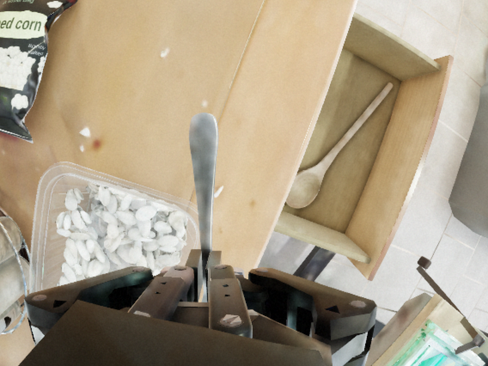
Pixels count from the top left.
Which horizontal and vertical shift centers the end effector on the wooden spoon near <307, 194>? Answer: 6.2 inches to the right and 0.8 inches up
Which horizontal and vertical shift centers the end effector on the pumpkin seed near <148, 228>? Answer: 2.0 inches to the left and 0.5 inches up
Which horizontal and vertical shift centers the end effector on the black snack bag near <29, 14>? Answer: 6.8 inches to the left and 8.4 inches up
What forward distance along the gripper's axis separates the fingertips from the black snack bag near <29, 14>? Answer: about 1.8 inches
